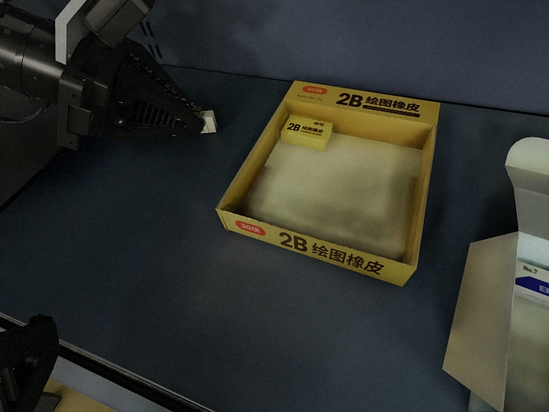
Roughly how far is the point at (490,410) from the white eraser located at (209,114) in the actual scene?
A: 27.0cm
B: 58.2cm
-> A
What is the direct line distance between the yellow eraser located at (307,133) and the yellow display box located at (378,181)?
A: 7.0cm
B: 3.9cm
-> A
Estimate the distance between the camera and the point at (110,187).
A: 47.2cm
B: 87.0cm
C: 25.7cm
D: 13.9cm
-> C
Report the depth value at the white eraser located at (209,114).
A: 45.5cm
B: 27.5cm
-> B
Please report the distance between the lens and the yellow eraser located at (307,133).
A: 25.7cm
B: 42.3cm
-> A
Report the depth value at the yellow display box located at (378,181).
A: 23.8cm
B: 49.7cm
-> A
